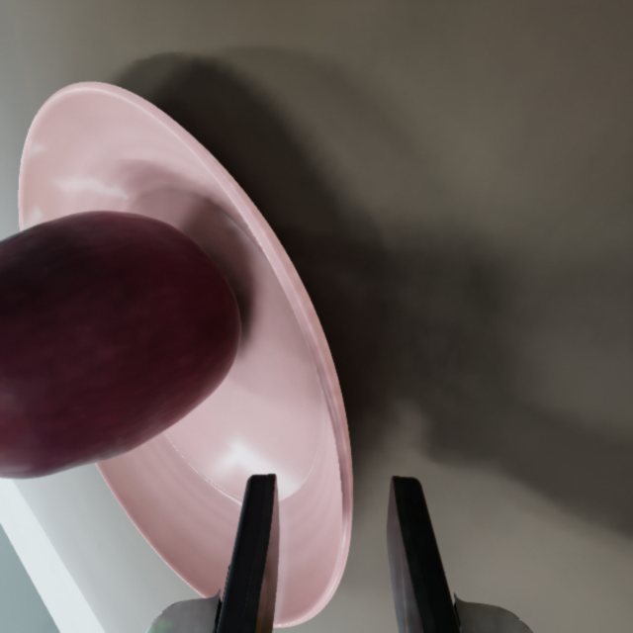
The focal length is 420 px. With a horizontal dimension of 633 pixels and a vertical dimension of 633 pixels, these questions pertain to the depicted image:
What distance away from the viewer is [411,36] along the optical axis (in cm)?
8.7

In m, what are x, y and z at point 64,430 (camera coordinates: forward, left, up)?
(0.096, 0.058, -0.026)

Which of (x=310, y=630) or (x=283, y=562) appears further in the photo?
(x=310, y=630)

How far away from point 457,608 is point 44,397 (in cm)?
9.1

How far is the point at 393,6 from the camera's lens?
0.088m

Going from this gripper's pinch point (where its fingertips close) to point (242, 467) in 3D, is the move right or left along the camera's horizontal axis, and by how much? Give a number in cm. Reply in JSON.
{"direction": "left", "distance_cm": 3.5}

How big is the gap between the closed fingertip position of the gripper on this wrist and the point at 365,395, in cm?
3.6

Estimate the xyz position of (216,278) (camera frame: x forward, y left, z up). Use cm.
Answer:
(12.4, 3.0, 1.1)

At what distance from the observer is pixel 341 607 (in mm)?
169

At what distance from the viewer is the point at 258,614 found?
2.59 inches

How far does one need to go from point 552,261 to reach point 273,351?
8.7 centimetres

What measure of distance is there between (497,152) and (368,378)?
6.8cm

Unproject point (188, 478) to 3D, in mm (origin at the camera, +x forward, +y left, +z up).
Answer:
(209, 64, -81)

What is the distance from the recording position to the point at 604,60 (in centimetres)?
6.9

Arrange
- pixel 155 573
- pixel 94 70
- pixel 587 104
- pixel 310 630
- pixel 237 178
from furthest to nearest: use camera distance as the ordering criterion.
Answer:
pixel 155 573
pixel 310 630
pixel 94 70
pixel 237 178
pixel 587 104

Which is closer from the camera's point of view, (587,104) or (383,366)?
(587,104)

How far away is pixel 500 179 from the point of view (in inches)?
3.32

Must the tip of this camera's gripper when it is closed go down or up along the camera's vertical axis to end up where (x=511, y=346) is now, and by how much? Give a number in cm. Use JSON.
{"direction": "up", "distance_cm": 3.8}

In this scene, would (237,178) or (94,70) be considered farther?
(94,70)

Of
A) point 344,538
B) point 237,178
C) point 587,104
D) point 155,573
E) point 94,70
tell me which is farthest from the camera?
point 155,573

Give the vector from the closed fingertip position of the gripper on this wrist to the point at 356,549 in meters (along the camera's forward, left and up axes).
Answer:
(0.052, -0.011, -0.041)

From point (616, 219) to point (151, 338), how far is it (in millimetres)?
101

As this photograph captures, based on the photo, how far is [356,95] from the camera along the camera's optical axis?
0.099m

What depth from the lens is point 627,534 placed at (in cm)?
8.9

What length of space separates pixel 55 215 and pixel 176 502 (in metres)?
0.147

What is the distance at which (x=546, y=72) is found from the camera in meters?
0.074

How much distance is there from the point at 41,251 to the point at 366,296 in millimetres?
83
